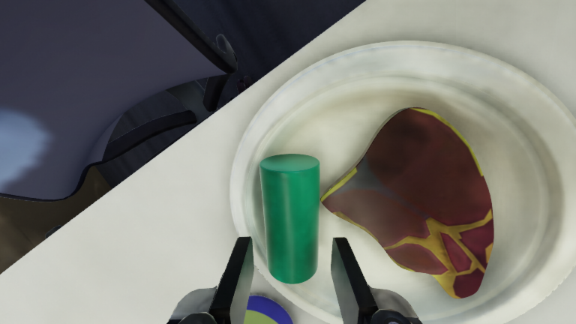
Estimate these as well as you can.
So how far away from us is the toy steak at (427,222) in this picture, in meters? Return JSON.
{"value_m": 0.091}
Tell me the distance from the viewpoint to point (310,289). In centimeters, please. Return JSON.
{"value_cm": 12.2}
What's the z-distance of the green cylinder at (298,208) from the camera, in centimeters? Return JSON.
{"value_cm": 8.7}
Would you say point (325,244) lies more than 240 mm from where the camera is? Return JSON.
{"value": false}
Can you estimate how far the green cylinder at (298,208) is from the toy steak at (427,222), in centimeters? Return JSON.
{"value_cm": 5.9}
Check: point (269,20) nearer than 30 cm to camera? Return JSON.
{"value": false}
